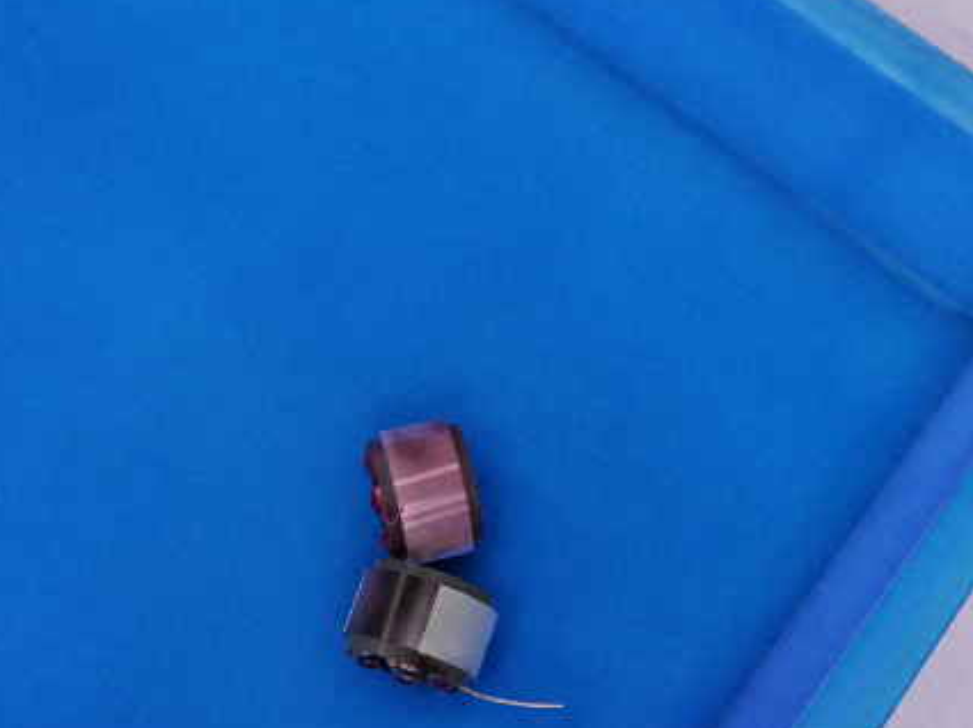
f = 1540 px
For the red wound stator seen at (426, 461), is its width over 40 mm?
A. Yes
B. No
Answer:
B
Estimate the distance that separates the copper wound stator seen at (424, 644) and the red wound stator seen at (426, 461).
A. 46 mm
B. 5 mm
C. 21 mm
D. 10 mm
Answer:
A
